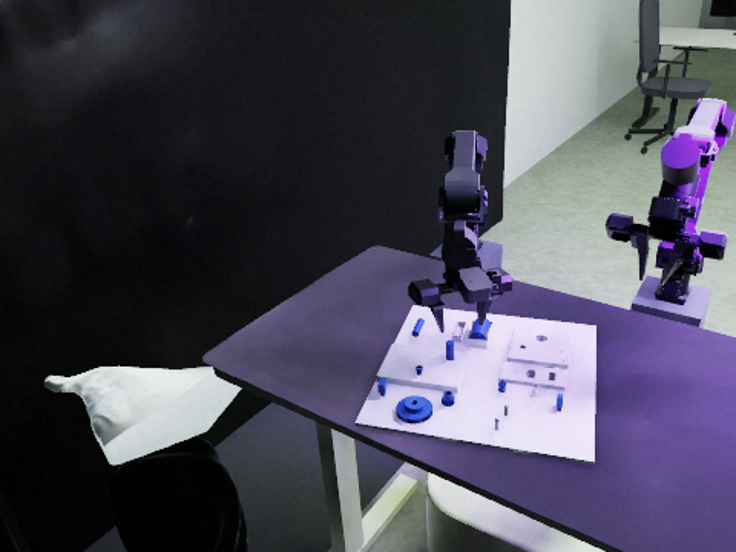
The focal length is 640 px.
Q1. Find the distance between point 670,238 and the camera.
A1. Estimated at 102.7 cm.

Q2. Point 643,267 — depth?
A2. Close to 102.5 cm.

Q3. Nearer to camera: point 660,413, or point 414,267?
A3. Point 660,413 is the nearer one.

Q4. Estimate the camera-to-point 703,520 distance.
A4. I'd say 84.5 cm.

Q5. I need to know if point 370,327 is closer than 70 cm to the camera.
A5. No.

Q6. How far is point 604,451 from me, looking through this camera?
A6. It's roughly 96.9 cm from the lens.

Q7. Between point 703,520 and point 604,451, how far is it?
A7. It's about 16.5 cm.

